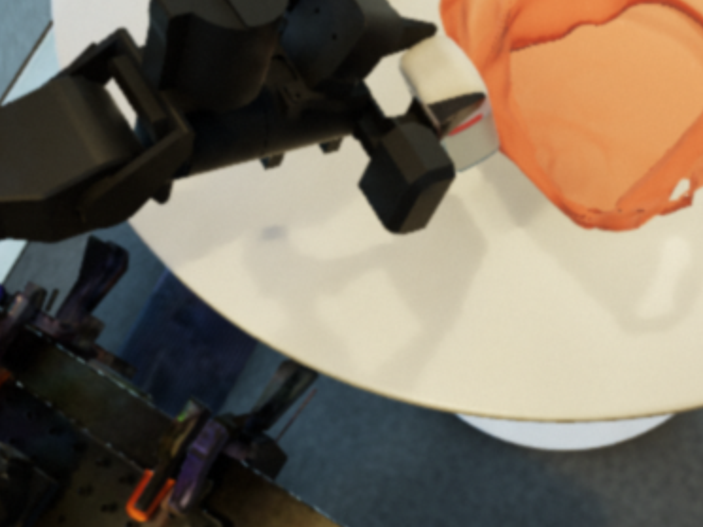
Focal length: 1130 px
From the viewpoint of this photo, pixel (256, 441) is 933 mm away.
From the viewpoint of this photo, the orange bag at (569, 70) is 905 mm away.
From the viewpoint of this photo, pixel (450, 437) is 1894 mm away.
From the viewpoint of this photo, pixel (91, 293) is 1012 mm away.
